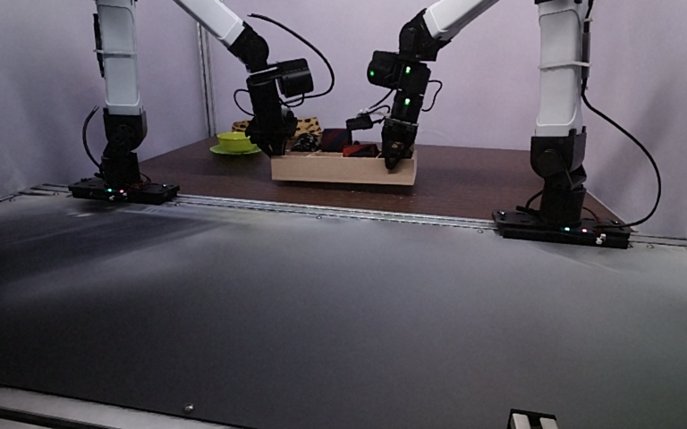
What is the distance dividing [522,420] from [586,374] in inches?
4.98

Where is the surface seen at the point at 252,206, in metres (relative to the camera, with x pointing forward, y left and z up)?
(0.809, 0.173, 0.016)

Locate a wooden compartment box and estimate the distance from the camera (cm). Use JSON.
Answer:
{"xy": [368, 173], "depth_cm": 89.0}

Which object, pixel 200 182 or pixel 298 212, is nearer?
pixel 298 212

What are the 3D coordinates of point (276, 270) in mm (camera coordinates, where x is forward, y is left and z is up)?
(562, 88, -74)

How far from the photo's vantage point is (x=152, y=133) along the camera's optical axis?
127.6cm

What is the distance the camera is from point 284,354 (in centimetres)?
40.4

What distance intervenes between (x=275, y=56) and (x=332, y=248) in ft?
3.471

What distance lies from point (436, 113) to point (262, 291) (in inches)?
43.60

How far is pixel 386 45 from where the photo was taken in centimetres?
139.5

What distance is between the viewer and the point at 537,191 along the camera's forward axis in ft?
3.108

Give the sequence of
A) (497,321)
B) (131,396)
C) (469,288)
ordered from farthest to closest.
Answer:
(469,288) → (497,321) → (131,396)

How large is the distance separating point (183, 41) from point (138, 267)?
1092mm

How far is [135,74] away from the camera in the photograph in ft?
2.486

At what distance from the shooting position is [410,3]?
4.399 ft

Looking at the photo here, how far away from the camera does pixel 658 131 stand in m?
0.825

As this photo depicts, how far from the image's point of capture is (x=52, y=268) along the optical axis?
55.1 centimetres
